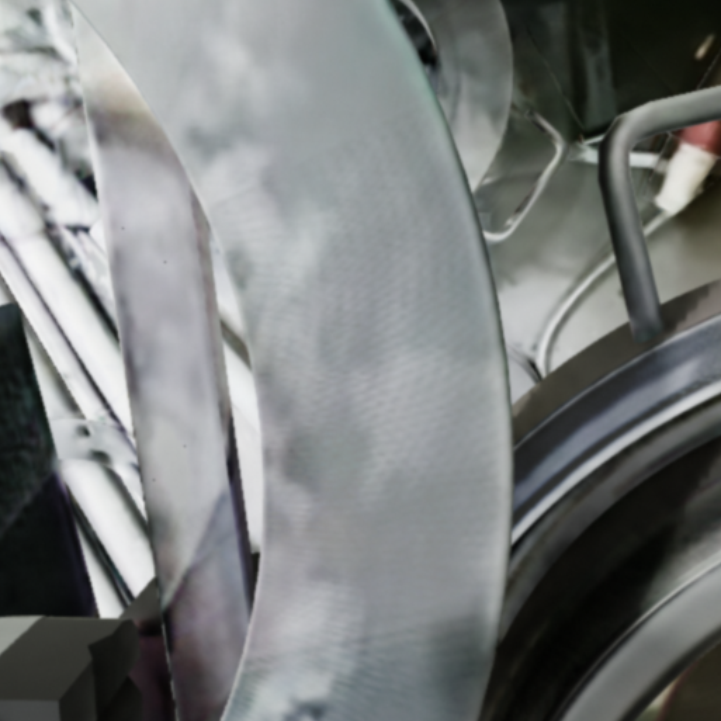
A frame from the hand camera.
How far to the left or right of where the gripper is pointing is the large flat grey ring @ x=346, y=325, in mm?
15 mm to the left
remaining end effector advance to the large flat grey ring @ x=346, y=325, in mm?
approx. 43 mm
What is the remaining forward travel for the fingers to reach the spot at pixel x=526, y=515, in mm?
approx. 85 mm
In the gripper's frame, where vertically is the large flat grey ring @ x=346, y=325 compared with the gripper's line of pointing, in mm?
34 mm up
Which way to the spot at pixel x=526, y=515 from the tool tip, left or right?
right
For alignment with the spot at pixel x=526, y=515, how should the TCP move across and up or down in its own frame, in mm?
20 mm to the right and 16 mm down
